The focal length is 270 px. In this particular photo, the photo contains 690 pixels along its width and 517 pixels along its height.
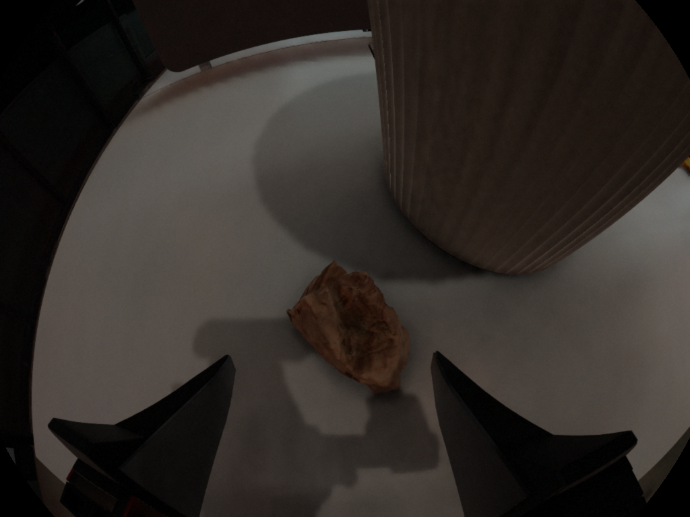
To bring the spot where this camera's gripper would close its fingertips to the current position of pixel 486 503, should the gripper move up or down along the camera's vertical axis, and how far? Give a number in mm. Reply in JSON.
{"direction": "down", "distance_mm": 24}

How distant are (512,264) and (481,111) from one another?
0.359 ft

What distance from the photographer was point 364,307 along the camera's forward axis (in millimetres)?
135

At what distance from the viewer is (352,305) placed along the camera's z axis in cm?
13.1

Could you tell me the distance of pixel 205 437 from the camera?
0.08 m

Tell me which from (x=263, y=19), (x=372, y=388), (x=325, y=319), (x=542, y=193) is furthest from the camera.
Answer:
(x=263, y=19)

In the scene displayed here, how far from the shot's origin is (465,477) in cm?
6.1

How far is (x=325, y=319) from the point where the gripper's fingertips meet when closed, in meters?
0.02

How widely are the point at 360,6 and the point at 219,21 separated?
0.815 ft

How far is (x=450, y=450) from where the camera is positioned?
7.4cm

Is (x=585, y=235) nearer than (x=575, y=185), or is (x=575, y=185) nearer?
(x=575, y=185)

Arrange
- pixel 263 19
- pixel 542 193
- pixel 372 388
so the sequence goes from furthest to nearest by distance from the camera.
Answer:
pixel 263 19 → pixel 372 388 → pixel 542 193

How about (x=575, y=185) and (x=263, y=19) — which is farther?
(x=263, y=19)

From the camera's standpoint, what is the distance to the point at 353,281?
130mm

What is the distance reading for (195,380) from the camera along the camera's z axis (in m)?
0.09

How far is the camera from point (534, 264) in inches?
5.68

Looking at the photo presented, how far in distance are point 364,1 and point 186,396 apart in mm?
543

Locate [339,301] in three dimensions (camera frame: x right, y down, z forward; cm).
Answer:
(-0.3, 2.1, 12.9)

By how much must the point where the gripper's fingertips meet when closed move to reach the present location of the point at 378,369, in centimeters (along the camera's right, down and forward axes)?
(2.3, 0.9, 1.7)

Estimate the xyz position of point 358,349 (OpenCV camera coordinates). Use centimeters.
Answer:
(0.7, 4.6, 12.9)

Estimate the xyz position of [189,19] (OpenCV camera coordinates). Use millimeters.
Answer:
(-275, -423, 281)

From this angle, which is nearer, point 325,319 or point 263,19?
point 325,319

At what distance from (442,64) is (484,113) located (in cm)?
2.3

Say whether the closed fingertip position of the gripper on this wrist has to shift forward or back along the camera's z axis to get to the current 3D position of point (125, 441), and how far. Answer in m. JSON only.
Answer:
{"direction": "back", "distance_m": 0.064}

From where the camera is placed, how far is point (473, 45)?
57 mm

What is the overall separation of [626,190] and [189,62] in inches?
24.59

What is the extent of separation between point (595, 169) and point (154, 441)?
0.17m
